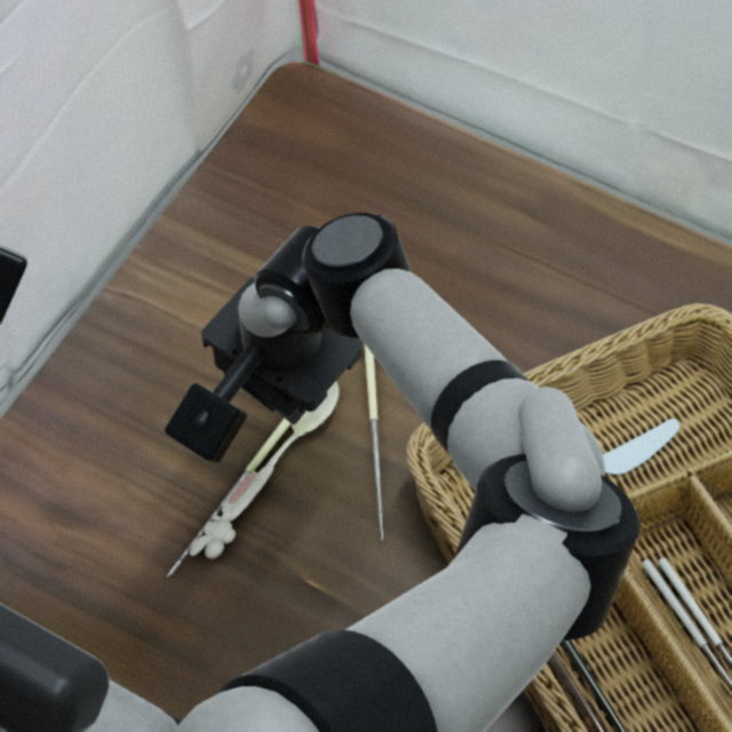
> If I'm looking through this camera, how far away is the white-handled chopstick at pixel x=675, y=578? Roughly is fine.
Its depth is about 5 feet.
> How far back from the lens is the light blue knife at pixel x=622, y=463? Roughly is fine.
Estimated at 5 feet.
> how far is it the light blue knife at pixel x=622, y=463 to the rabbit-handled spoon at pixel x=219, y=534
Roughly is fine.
The distance is about 1 foot.
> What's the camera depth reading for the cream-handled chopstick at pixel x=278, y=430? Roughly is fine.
5 feet, roughly.
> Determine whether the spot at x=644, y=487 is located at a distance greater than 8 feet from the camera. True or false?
False.
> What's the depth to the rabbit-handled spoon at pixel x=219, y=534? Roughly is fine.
Roughly 5 feet.
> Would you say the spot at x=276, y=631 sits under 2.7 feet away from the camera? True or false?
False.
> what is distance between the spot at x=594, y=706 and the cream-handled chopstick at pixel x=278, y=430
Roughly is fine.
Estimated: 1 foot.
